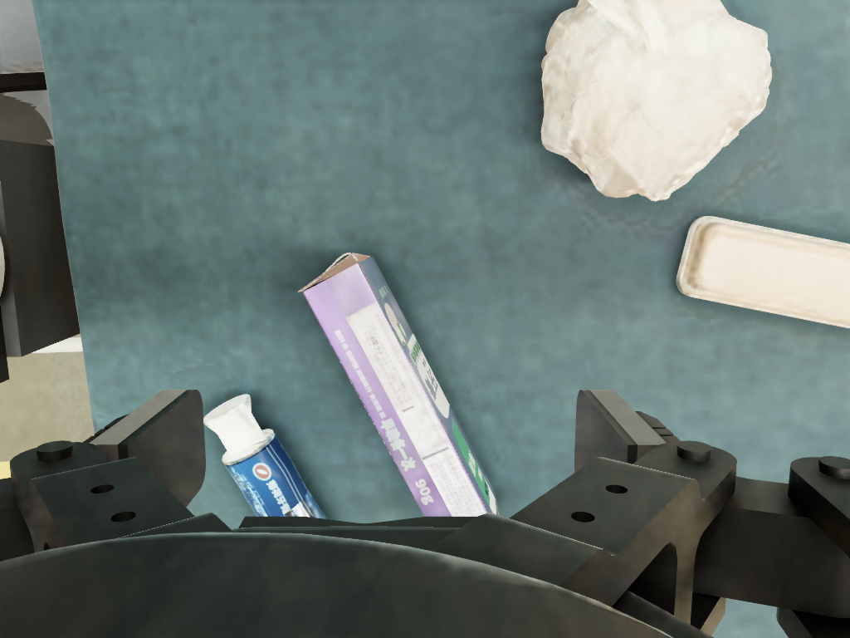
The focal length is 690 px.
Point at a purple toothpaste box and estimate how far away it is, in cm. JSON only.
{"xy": [354, 292], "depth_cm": 39.1}
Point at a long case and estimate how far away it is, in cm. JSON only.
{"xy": [717, 275], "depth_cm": 41.7}
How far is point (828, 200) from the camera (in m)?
0.433
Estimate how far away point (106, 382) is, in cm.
45.8
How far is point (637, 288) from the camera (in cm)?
44.4
